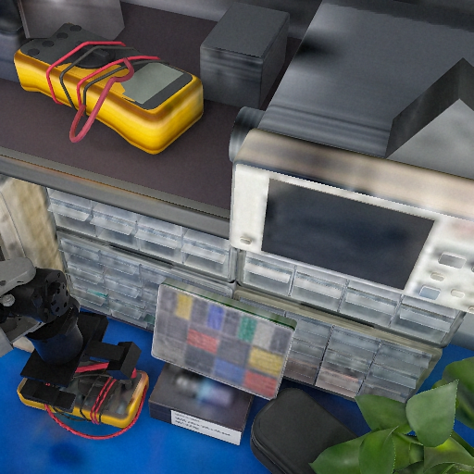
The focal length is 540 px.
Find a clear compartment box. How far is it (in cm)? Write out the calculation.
Position in the image: (239, 355)
Endpoints: (155, 317), (286, 361)
Size in the image = √((286 − 155)² + (361 − 317)²) = 138 px
Actual size ≈ 19.5 cm
Distance from the camera = focal length × actual size / size in the image = 540 × 19.5 / 138 = 76.3 cm
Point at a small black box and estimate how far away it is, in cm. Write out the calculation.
Position in the image: (180, 386)
Endpoints: (153, 388), (247, 419)
Size in the image = √((247 − 153)² + (419 − 388)²) = 99 px
Actual size ≈ 14.1 cm
Distance from the camera = focal length × actual size / size in the image = 540 × 14.1 / 99 = 76.9 cm
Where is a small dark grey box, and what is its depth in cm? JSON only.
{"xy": [230, 69], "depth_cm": 53.0}
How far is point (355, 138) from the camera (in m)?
0.381
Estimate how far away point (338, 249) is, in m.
0.384
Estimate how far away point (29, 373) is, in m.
0.688
